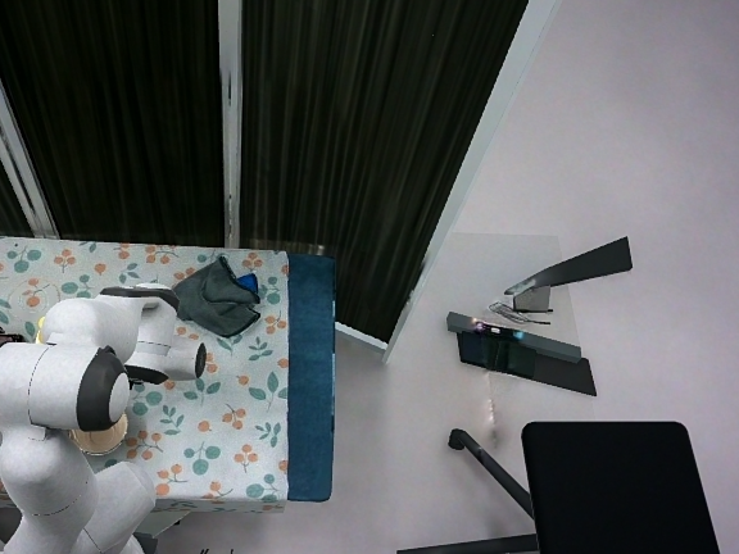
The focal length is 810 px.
- How much deeper does the surface at (x=486, y=334) sit in the image than the grey cloth located at (x=226, y=295)?
- About 86 cm
- Can you tell me which is farther away, the surface at (x=13, y=480) or the surface at (x=549, y=454)?
- The surface at (x=549, y=454)
- How much more distant from the viewpoint is the surface at (x=575, y=543) than the surface at (x=90, y=357)?
- About 90 cm
- I need to know if the surface at (x=72, y=411) is closer than 200 cm to the camera. (yes/no)
- Yes
- How far off is the surface at (x=254, y=291) from whoever took this picture?
- About 192 cm
